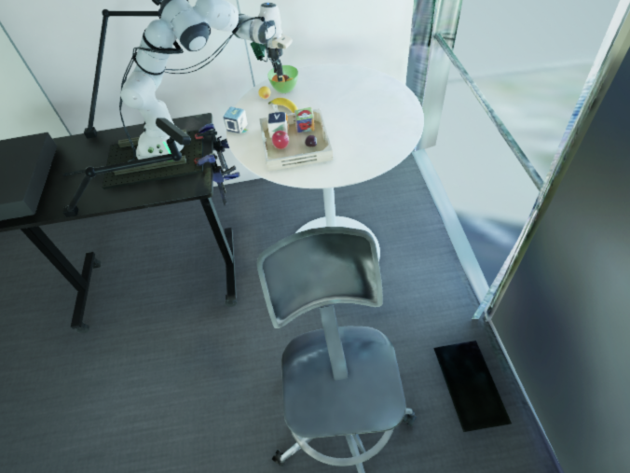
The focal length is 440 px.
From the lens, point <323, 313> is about 1.8 m away.
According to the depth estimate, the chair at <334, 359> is 1.8 m from the camera.
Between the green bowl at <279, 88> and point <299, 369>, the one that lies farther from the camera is the green bowl at <279, 88>.
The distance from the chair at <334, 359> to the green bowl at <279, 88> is 1.3 m.
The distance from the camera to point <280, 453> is 2.1 m.
